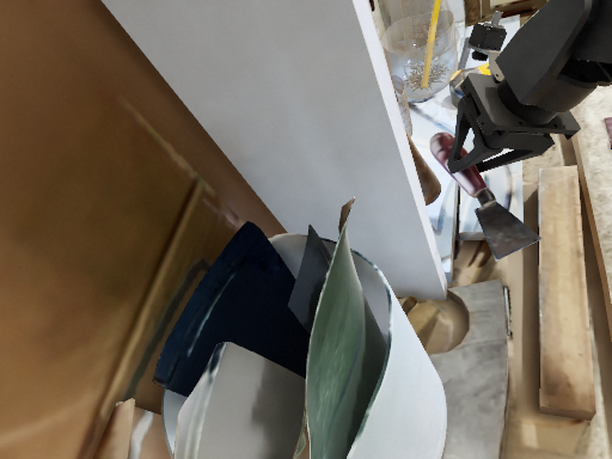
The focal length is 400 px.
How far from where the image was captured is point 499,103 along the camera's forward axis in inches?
13.97

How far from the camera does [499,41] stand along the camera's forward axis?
0.40 m

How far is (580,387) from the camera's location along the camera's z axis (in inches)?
13.23

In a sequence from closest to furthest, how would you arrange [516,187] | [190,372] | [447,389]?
[190,372]
[447,389]
[516,187]

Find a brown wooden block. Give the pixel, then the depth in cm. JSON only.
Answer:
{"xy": [563, 199], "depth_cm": 43.1}

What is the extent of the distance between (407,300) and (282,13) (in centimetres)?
33.7

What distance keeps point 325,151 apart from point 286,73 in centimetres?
6.8

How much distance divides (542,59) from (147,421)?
391mm

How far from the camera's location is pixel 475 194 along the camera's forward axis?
0.42 metres

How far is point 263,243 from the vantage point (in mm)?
311

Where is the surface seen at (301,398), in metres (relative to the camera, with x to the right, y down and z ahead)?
(-0.003, 0.138, 0.325)

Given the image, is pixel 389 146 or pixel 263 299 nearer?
pixel 389 146

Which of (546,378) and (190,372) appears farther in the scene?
(546,378)

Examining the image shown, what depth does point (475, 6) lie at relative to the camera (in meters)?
0.68

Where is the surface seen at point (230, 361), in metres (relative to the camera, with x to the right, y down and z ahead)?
(-0.047, 0.082, 0.248)

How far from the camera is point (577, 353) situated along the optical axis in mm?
350

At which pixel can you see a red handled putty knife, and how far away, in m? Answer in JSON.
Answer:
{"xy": [493, 225], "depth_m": 0.406}

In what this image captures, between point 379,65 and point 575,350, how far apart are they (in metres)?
0.31

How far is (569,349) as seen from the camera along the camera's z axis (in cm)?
35.4
